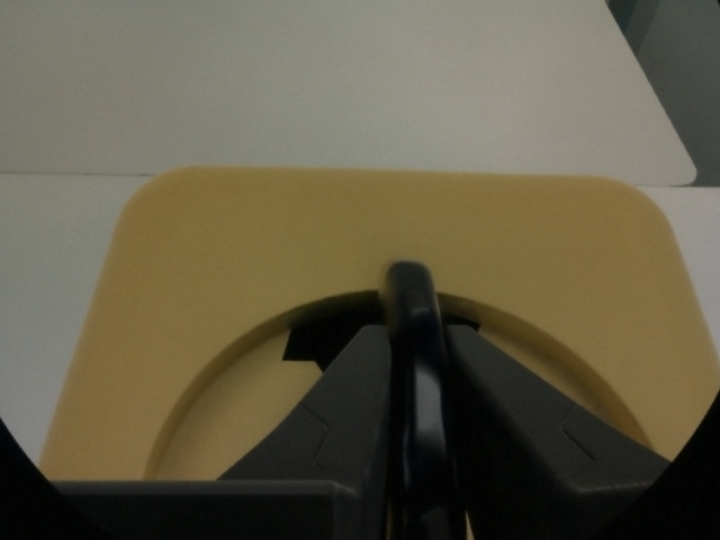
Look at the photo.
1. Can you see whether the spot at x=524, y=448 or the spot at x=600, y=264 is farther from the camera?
the spot at x=600, y=264
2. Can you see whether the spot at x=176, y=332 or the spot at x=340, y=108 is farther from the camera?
the spot at x=340, y=108
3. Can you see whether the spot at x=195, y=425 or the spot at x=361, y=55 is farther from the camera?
the spot at x=361, y=55
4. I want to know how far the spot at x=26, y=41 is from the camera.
62.7 centimeters
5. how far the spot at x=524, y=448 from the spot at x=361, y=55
61.0 centimeters
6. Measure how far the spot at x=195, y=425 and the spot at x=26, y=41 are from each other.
58.8 centimeters
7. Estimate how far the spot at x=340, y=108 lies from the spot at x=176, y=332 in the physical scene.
44.9 centimeters
